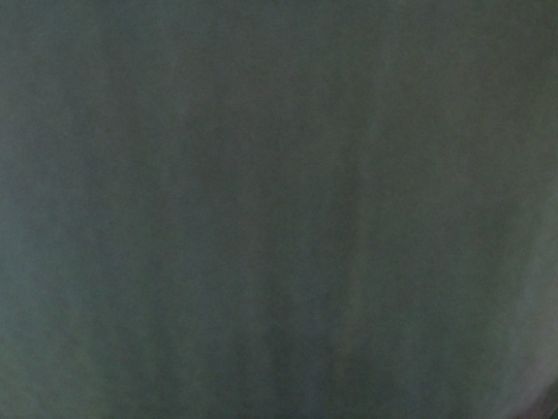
Judging by eye, the spot at (233,74) is 1.4 inches from the camera.
From where the picture was taken, the spot at (241,329) is about 1.8 inches away.
The camera depth at the spot at (502,276) is 1.9 inches.
